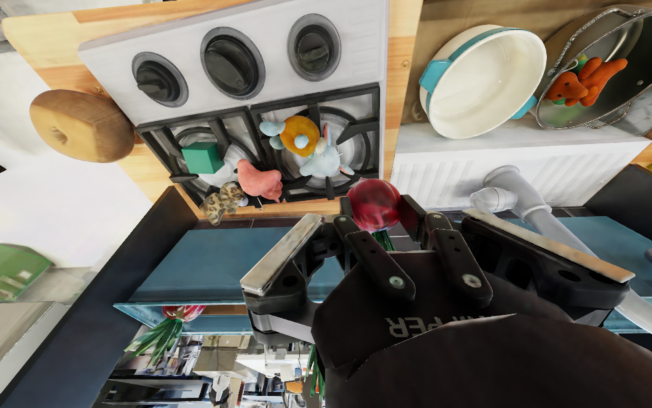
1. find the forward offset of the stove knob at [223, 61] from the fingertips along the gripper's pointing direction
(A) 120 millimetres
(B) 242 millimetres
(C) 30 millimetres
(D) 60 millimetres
D
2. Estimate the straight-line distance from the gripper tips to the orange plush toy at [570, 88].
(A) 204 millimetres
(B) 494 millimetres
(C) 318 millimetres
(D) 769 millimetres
C
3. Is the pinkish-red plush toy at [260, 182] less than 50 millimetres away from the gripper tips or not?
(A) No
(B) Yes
A
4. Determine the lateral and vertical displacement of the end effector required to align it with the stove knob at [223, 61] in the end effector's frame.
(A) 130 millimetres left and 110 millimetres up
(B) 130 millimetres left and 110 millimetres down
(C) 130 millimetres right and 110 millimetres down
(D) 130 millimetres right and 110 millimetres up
A
